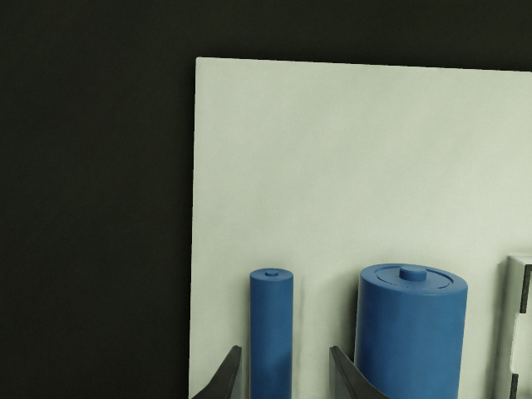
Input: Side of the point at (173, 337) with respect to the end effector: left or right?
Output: Left
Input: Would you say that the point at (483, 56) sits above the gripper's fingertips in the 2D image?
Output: Yes
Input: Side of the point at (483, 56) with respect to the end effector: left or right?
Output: Right
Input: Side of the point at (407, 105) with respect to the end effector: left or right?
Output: Right
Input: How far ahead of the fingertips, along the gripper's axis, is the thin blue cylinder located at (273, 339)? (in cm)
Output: 1.0 centimeters
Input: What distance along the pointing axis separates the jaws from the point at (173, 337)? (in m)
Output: 0.032 meters
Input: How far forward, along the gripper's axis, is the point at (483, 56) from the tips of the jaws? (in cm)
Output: 2.7 centimeters
